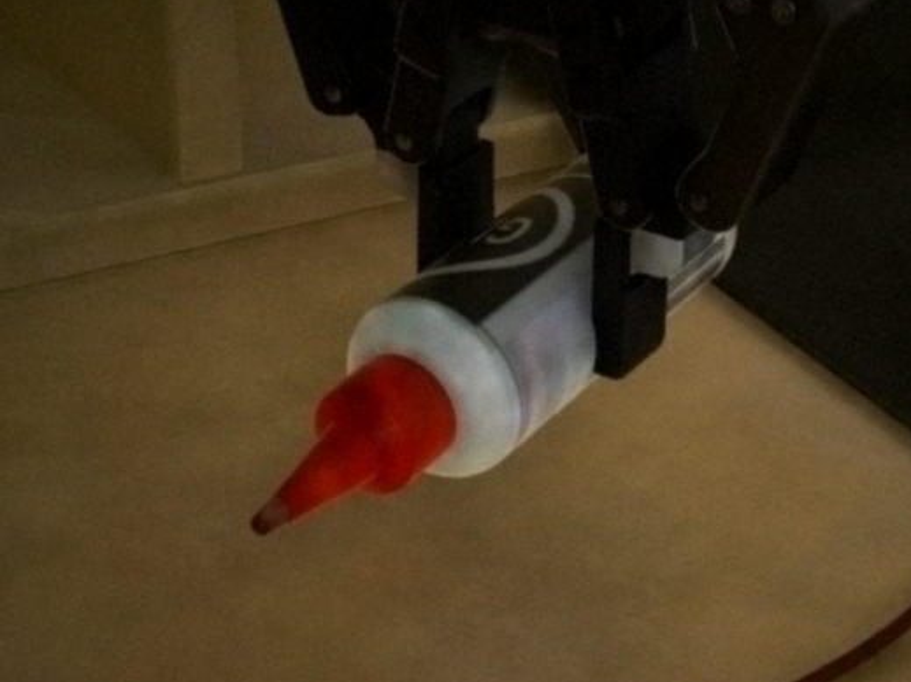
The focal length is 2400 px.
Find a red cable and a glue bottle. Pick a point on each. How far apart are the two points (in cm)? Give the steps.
Red cable: pixel (876, 642), depth ≈ 48.5 cm
Glue bottle: pixel (487, 290), depth ≈ 49.0 cm
Offset across the image ≈ 10.7 cm
Depth offset = 49.0 − 48.5 = 0.5 cm
Distance = √(offset across the image² + depth offset²) = √(10.7² + 0.5²) = 10.7 cm
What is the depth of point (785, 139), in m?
0.469
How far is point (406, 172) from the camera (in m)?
0.518
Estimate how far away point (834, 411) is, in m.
0.576
